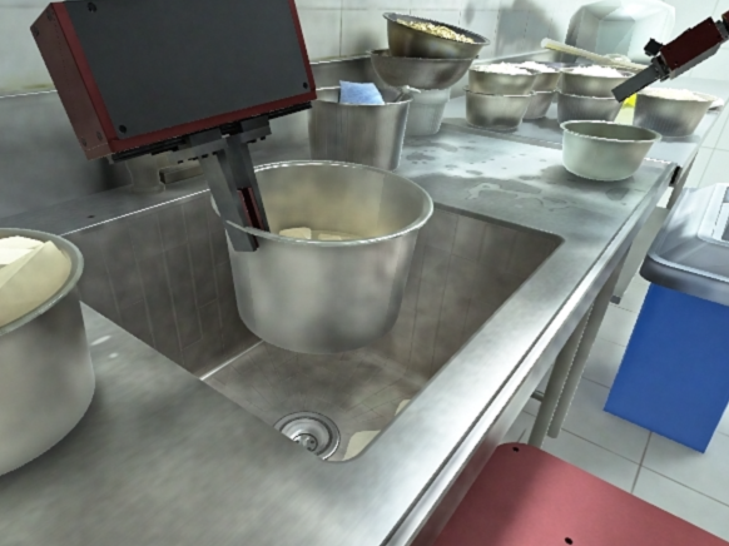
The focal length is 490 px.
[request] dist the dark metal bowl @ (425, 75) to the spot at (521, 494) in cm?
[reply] 86.1 cm
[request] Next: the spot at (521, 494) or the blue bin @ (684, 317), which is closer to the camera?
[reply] the spot at (521, 494)
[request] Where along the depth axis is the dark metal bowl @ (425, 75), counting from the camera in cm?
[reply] 108.9 cm
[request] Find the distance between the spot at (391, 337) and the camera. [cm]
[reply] 95.0 cm
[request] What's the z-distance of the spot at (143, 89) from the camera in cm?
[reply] 27.4 cm
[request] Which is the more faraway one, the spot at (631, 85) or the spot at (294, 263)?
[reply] the spot at (631, 85)
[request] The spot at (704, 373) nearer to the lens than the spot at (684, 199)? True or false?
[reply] true
